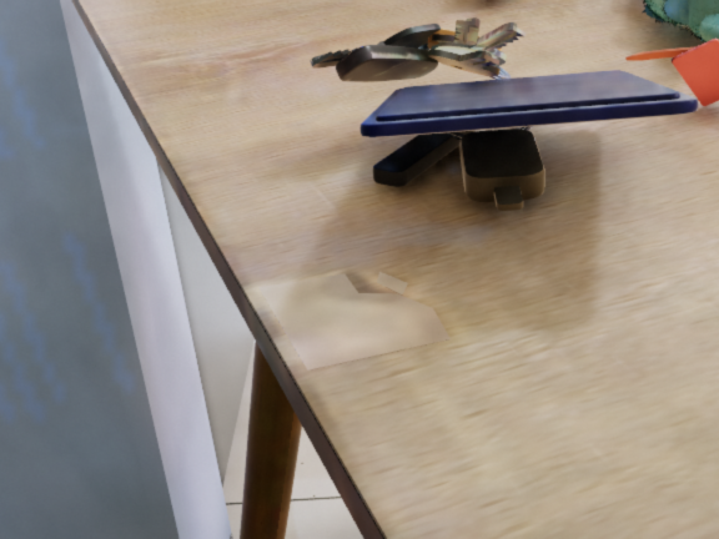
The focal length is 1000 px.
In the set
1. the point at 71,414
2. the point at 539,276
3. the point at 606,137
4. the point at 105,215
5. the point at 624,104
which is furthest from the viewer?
the point at 71,414

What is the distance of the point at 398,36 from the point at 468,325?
0.12m

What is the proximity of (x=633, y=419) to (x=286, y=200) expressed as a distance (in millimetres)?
131

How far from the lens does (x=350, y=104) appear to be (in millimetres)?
349

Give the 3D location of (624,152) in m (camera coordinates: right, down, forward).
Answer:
(0.079, -0.035, 0.292)

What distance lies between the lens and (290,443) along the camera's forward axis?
2.651ft

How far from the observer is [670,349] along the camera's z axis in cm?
20.3

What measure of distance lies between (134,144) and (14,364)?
0.20 meters

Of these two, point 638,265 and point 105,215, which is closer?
point 638,265

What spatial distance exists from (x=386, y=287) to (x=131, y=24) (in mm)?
286

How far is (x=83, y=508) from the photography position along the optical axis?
89.9 cm

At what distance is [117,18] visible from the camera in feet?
1.58

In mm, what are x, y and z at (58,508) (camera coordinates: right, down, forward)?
(-268, 213, 899)

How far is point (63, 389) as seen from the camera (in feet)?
2.74

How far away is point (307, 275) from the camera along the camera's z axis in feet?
0.80

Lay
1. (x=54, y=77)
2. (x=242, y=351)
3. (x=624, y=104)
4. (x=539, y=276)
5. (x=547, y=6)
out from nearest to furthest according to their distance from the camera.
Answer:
1. (x=624, y=104)
2. (x=539, y=276)
3. (x=547, y=6)
4. (x=54, y=77)
5. (x=242, y=351)

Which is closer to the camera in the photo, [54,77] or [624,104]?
[624,104]

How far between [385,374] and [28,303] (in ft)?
2.13

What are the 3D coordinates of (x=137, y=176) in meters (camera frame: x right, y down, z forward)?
(-0.186, -0.078, 0.845)

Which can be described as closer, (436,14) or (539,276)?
(539,276)

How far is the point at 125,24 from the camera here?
1.545 ft

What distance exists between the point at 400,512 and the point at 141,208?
0.71m

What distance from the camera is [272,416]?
0.78 metres
